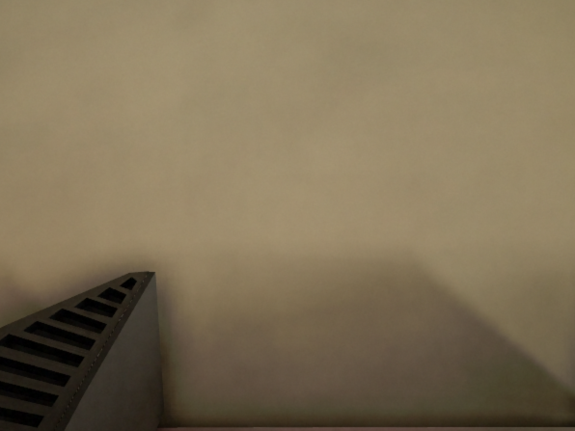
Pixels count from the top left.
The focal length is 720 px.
Query: How far into the scene is point (231, 426), counting from the camera?
Result: About 5.2 in
Query: Please tell me the depth of point (398, 190) as seen from the camera.
Result: About 5.6 in
Query: Is the camera more than 3 in away from point (195, 301)?
Result: Yes
Query: How far away does point (53, 39) sit from the point where this was shot?
Result: About 5.9 in
